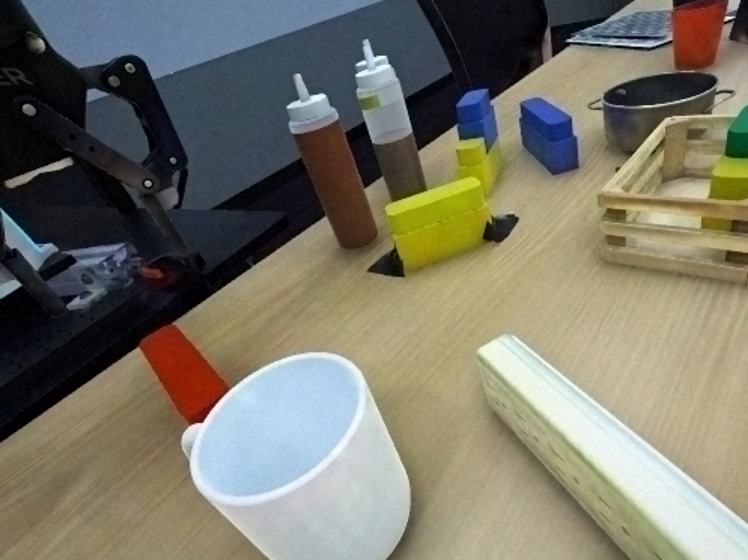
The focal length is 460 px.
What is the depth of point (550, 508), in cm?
22.9
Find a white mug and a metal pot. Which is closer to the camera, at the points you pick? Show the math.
White mug: pixel (258, 461), depth ≈ 23.4 cm
Metal pot: pixel (644, 97), depth ≈ 57.8 cm
Compare the depths: 23.4 < 57.8
Answer: white mug
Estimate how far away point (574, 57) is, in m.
0.975
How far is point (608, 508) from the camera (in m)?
0.193
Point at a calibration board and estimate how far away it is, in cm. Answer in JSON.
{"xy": [646, 21], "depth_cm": 102.7}
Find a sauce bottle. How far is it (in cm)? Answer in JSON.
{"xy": [402, 148], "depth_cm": 51.3}
